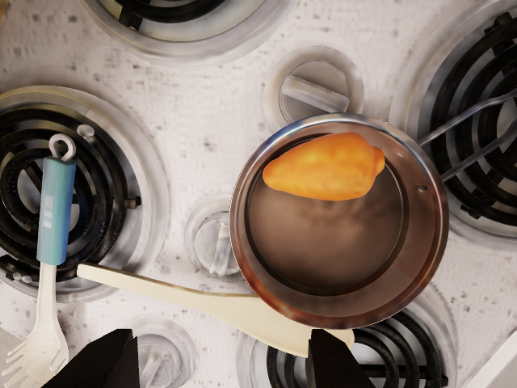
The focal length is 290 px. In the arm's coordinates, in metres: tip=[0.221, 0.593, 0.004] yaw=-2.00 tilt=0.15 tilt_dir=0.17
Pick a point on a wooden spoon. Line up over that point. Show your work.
Wooden spoon: at (265, 318)
Spot straight below the gripper: (247, 262)
Gap right in the picture ≈ 0.010 m
Gap up in the picture ≈ -0.027 m
Picture right, in the arm's axes = (cos(yaw), sin(yaw)) = (cos(-2.00), sin(-2.00)) = (-0.416, -0.909)
Picture up, in the arm's axes = (-sin(yaw), cos(yaw)) = (0.909, -0.416)
Move = gap right × picture right + gap up × picture up = 0.010 × (-0.416, -0.909) + (-0.027) × (0.909, -0.416) = (-0.029, 0.002) m
Goal = tip + move = (0.221, 0.593) + (-0.029, 0.002) = (0.192, 0.595) m
Length of the move = √((-0.029)² + 0.002²) = 0.029 m
Lined up already (within 0.02 m)? 0.029 ≥ 0.02, so no
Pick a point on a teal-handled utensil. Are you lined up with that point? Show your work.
Teal-handled utensil: at (35, 356)
Spot straight below the gripper: (247, 262)
Gap right in the picture ≈ -0.145 m
Gap up in the picture ≈ -0.074 m
Picture right, in the arm's axes = (cos(yaw), sin(yaw)) = (cos(-2.00), sin(-2.00)) = (-0.416, -0.909)
Picture up, in the arm's axes = (-sin(yaw), cos(yaw)) = (0.909, -0.416)
Move = gap right × picture right + gap up × picture up = -0.145 × (-0.416, -0.909) + (-0.074) × (0.909, -0.416) = (-0.007, 0.163) m
Goal = tip + move = (0.221, 0.593) + (-0.007, 0.163) = (0.214, 0.756) m
Length of the move = √((-0.007)² + 0.163²) = 0.163 m
Lined up (within 0.02 m)? 0.163 ≥ 0.02, so no
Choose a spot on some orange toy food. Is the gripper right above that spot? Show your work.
Orange toy food: at (322, 170)
Spot straight below the gripper: (247, 262)
Gap right in the picture ≈ 0.036 m
Gap up in the picture ≈ 0.056 m
Picture right, in the arm's axes = (cos(yaw), sin(yaw)) = (cos(-2.00), sin(-2.00)) = (-0.416, -0.909)
Picture up, in the arm's axes = (-sin(yaw), cos(yaw)) = (0.909, -0.416)
Move = gap right × picture right + gap up × picture up = 0.036 × (-0.416, -0.909) + 0.056 × (0.909, -0.416) = (0.036, -0.056) m
Goal = tip + move = (0.221, 0.593) + (0.036, -0.056) = (0.257, 0.537) m
Length of the move = √(0.036² + (-0.056)²) = 0.067 m
Lined up (within 0.02 m)? 0.067 ≥ 0.02, so no
